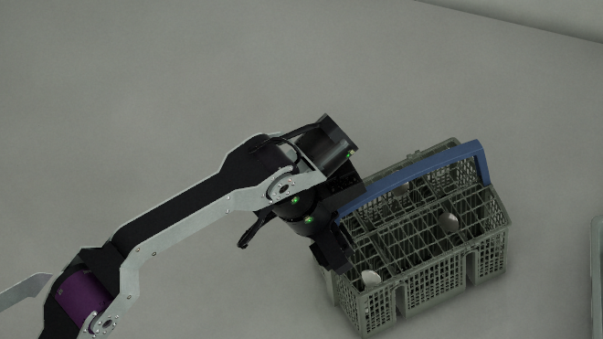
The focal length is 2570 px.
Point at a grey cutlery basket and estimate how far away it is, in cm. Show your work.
Location: (473, 217)
Opposite edges: (323, 277), (497, 193)
Size in pixels = sqrt((497 - 323)^2 + (277 - 193)^2) = 193 px
Real size: about 23.9 cm
Depth = focal length * real size / size in pixels = 2570 * 23.9 / 193 = 318.3 cm
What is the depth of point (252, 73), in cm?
343.2
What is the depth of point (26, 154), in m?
3.394
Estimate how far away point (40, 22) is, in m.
3.501
